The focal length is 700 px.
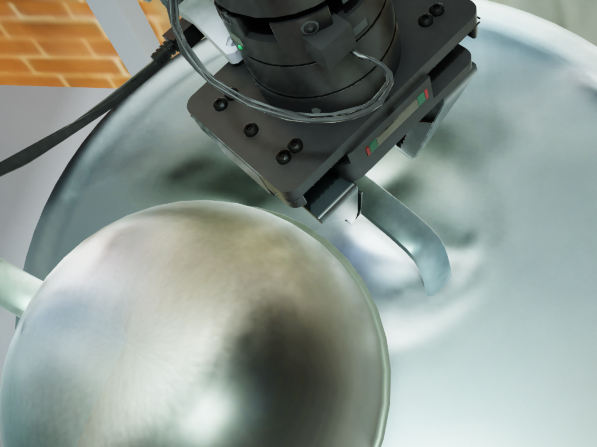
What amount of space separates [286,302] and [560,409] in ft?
0.46

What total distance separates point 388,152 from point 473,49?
0.316 feet

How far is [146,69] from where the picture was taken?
0.31 metres

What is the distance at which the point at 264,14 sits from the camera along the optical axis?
20.6 cm

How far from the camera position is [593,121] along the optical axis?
40.1 centimetres

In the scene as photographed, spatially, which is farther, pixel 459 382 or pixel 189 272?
pixel 459 382

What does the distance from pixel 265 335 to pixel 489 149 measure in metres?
0.18

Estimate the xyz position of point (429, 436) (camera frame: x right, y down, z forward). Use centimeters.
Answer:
(6.2, 10.1, 33.0)

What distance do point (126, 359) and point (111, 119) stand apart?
22.8cm

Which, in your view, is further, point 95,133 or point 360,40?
point 95,133

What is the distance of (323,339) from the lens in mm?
311

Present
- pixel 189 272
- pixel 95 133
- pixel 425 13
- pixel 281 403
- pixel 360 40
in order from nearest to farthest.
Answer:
1. pixel 360 40
2. pixel 425 13
3. pixel 281 403
4. pixel 189 272
5. pixel 95 133

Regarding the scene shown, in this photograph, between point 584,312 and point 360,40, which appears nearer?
point 360,40

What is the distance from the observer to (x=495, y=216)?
1.236 feet

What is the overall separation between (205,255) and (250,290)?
2.8 cm

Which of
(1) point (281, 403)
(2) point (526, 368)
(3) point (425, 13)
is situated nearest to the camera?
(3) point (425, 13)

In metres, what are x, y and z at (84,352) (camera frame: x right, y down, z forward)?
(-0.094, 0.057, 0.308)

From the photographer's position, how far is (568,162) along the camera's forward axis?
38.8 centimetres

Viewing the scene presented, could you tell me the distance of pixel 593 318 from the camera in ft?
1.13

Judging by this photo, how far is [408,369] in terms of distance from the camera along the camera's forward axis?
1.135 feet

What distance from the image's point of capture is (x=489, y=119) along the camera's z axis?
0.41 metres

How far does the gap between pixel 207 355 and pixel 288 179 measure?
0.09 metres

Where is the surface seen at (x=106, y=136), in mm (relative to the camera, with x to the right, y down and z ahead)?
(-130, -59, 476)
